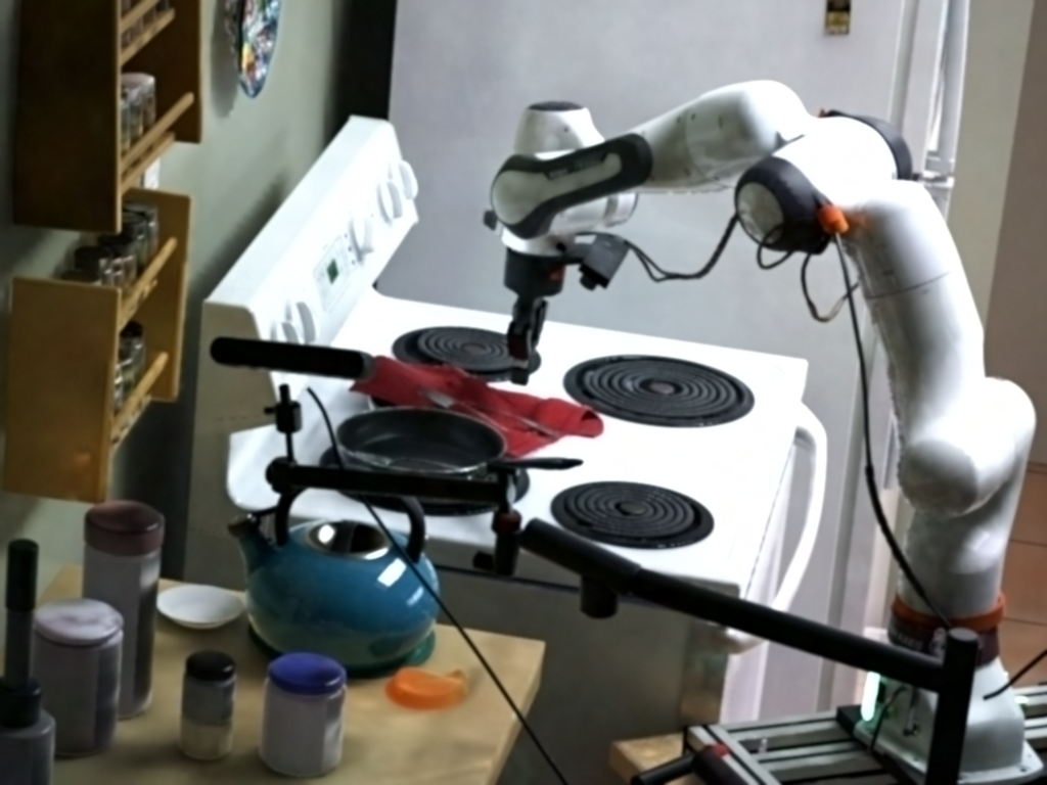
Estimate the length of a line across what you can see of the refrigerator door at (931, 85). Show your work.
Actual size: about 7.5 cm
Edge pixels: (906, 82), (962, 89)
Apparent size = sqrt((962 - 906)^2 + (89 - 82)^2) = 56 px
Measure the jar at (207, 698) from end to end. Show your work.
Actual size: about 10.6 cm
Edge pixels: (204, 758), (211, 650)
Apparent size = sqrt((211 - 204)^2 + (758 - 650)^2) = 108 px
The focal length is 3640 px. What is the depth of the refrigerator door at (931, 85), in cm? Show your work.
Distance = focal length * actual size / apparent size = 3640 * 7.5 / 56 = 487.5 cm
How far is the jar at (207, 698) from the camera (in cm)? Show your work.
Distance = focal length * actual size / apparent size = 3640 * 10.6 / 108 = 357.3 cm
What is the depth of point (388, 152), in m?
4.719
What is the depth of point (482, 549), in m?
4.109
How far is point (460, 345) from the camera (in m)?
4.688
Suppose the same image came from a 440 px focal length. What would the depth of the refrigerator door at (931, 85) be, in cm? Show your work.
Distance = focal length * actual size / apparent size = 440 * 7.5 / 56 = 58.9 cm
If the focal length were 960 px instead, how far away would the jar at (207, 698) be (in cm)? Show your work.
Distance = focal length * actual size / apparent size = 960 * 10.6 / 108 = 94.2 cm
